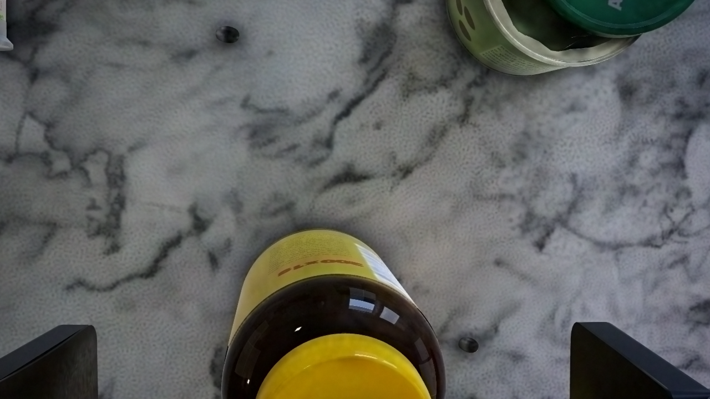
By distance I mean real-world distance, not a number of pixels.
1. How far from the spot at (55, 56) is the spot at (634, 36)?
0.272 m
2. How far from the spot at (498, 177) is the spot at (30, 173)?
0.240 m
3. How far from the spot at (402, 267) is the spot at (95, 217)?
0.160 m
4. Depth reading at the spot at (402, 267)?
I'd estimate 0.357 m.
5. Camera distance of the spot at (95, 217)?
That's 0.337 m.
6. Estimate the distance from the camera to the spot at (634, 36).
The spot at (634, 36) sits about 0.293 m away.
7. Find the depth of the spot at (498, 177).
It's about 0.358 m away.
